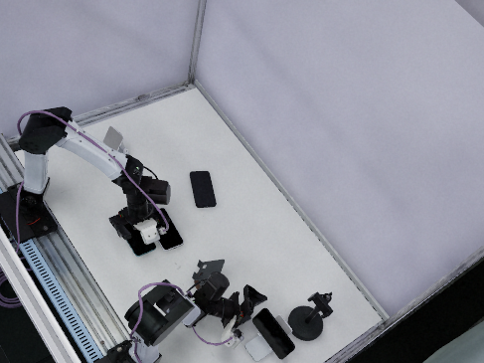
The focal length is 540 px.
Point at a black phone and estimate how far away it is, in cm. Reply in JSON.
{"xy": [275, 343], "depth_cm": 156.6}
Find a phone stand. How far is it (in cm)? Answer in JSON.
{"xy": [258, 350], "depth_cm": 160.7}
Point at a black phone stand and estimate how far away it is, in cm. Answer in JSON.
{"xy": [299, 319], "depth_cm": 167.9}
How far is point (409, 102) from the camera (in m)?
1.335
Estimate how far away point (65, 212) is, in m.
1.686
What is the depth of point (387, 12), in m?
1.275
